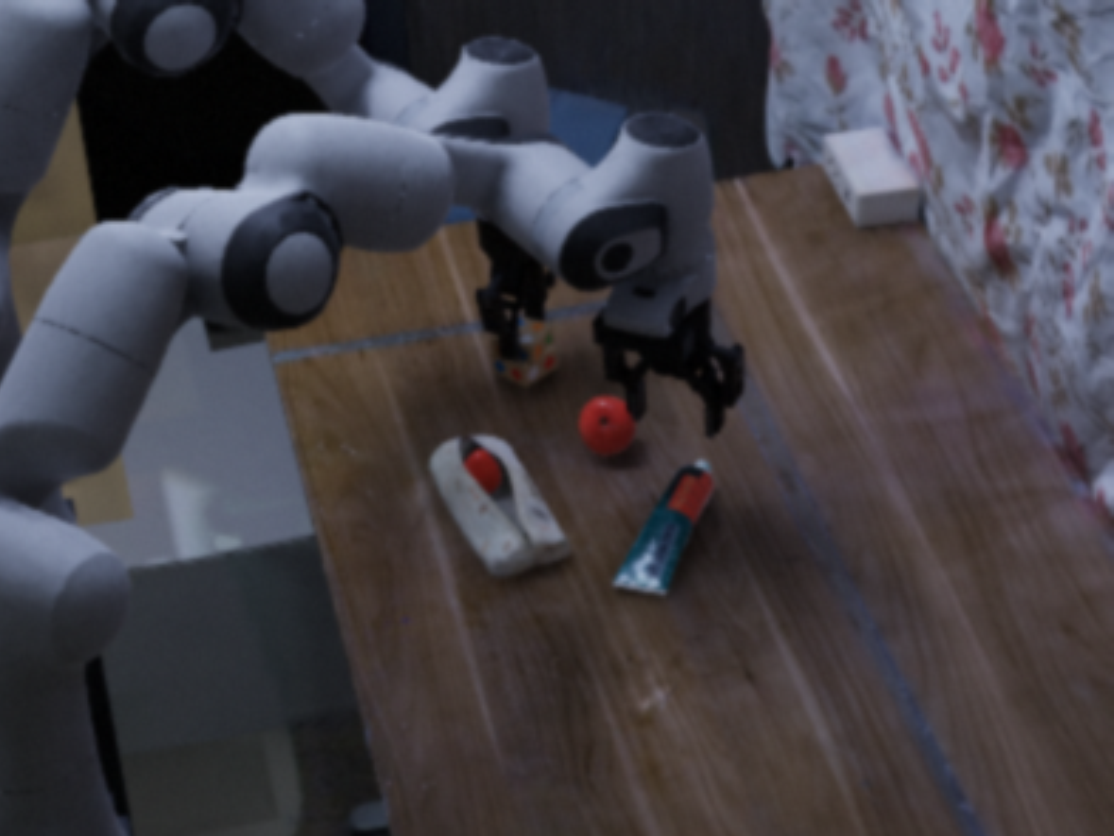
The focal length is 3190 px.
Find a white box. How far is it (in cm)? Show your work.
Position in the image: (871, 188)
Edges: (839, 196), (901, 160)
Apparent size = √((901 − 839)² + (196 − 160)²) = 72 px
True size ≈ 7.8 cm
Depth = focal length × true size ÷ apparent size = 3190 × 7.8 ÷ 72 = 345.6 cm
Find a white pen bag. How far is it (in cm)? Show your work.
Position in the image: (534, 534)
Edges: (459, 528), (532, 484)
Apparent size = √((532 − 459)² + (528 − 484)²) = 85 px
True size ≈ 8.5 cm
Depth = focal length × true size ÷ apparent size = 3190 × 8.5 ÷ 85 = 319.0 cm
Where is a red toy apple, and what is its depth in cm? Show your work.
Position in the image: (608, 423)
Edges: (606, 396), (606, 456)
Apparent size = 456 − 396 = 60 px
True size ≈ 5.9 cm
Depth = focal length × true size ÷ apparent size = 3190 × 5.9 ÷ 60 = 313.7 cm
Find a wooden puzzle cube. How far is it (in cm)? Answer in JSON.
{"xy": [537, 347], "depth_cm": 328.8}
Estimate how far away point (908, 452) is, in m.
3.165
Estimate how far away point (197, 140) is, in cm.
485.9
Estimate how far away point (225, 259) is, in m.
2.572
